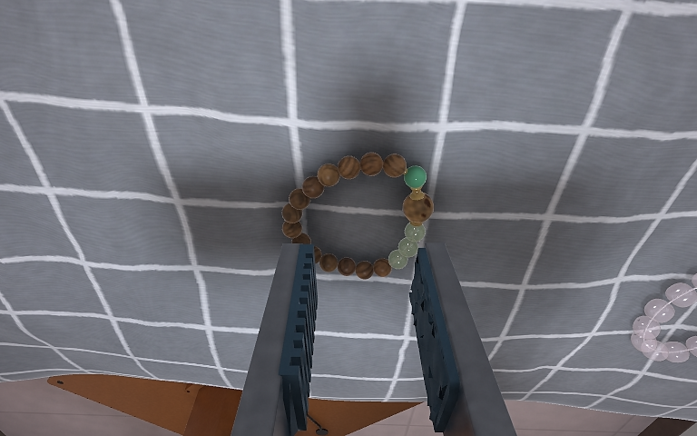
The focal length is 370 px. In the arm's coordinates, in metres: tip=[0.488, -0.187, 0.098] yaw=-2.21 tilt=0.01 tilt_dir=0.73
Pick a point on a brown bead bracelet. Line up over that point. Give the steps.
Brown bead bracelet: pixel (347, 167)
Where the gripper would land: (360, 199)
Error right in the image ≈ -0.005 m
Error up in the image ≈ 0.020 m
Image right, in the arm's axes = (cos(yaw), sin(yaw)) = (cos(-2.21), sin(-2.21)) = (-0.597, -0.803)
Image up, in the arm's axes = (-sin(yaw), cos(yaw)) = (0.803, -0.597)
Move = error right × image right + error up × image up = -0.005 × (-0.597, -0.803) + 0.020 × (0.803, -0.597) = (0.019, -0.008) m
New position = tip + move = (0.488, -0.187) + (0.019, -0.008) = (0.507, -0.195) m
Distance to move = √(0.019² + (-0.008)²) = 0.021 m
Lined up to begin with (within 0.02 m)? 0.021 ≥ 0.02, so no
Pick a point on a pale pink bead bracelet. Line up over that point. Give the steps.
Pale pink bead bracelet: pixel (683, 292)
Where the gripper would land: (360, 199)
Error right in the image ≈ 0.151 m
Error up in the image ≈ -0.049 m
Image right, in the arm's axes = (cos(yaw), sin(yaw)) = (cos(-2.21), sin(-2.21)) = (-0.597, -0.803)
Image up, in the arm's axes = (-sin(yaw), cos(yaw)) = (0.803, -0.597)
Move = error right × image right + error up × image up = 0.151 × (-0.597, -0.803) + (-0.049) × (0.803, -0.597) = (-0.129, -0.092) m
New position = tip + move = (0.488, -0.187) + (-0.129, -0.092) = (0.359, -0.279) m
Distance to move = √((-0.129)² + (-0.092)²) = 0.158 m
Lined up to begin with (within 0.02 m)? 0.158 ≥ 0.02, so no
